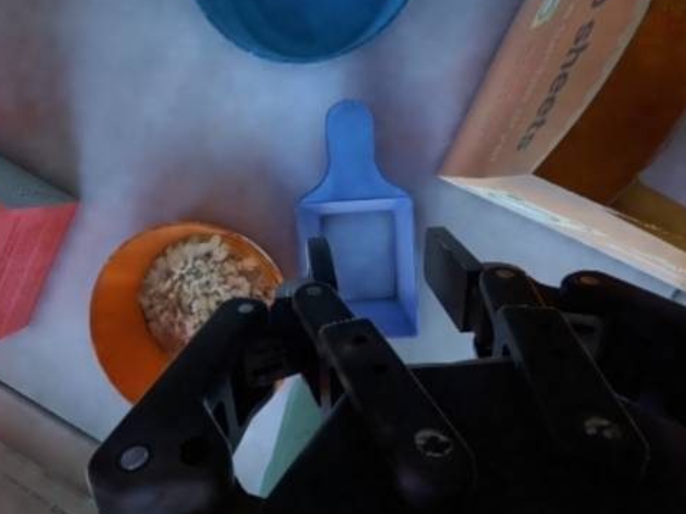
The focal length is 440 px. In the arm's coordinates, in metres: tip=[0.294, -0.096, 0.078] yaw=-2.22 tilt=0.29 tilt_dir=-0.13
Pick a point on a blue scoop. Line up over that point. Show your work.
Blue scoop: at (352, 127)
Going straight down, the gripper lands at: (363, 220)
Gap right in the picture ≈ -0.005 m
Gap up in the picture ≈ 0.054 m
Picture right, in the arm's axes = (cos(yaw), sin(yaw)) = (cos(-2.22), sin(-2.22)) = (-0.605, -0.797)
Picture up, in the arm's axes = (-sin(yaw), cos(yaw)) = (0.797, -0.605)
Move = gap right × picture right + gap up × picture up = -0.005 × (-0.605, -0.797) + 0.054 × (0.797, -0.605) = (0.046, -0.029) m
New position = tip + move = (0.294, -0.096) + (0.046, -0.029) = (0.340, -0.125) m
Distance to move = √(0.046² + (-0.029)²) = 0.054 m
Already lined up (within 0.02 m)? 0.054 ≥ 0.02, so no
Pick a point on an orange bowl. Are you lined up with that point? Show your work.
Orange bowl: at (118, 282)
Going straight down, the gripper lands at: (363, 220)
Gap right in the picture ≈ -0.148 m
Gap up in the picture ≈ -0.025 m
Picture right, in the arm's axes = (cos(yaw), sin(yaw)) = (cos(-2.22), sin(-2.22)) = (-0.605, -0.797)
Picture up, in the arm's axes = (-sin(yaw), cos(yaw)) = (0.797, -0.605)
Move = gap right × picture right + gap up × picture up = -0.148 × (-0.605, -0.797) + (-0.025) × (0.797, -0.605) = (0.070, 0.133) m
New position = tip + move = (0.294, -0.096) + (0.070, 0.133) = (0.364, 0.037) m
Distance to move = √(0.070² + 0.133²) = 0.150 m
Lined up (within 0.02 m)? 0.150 ≥ 0.02, so no
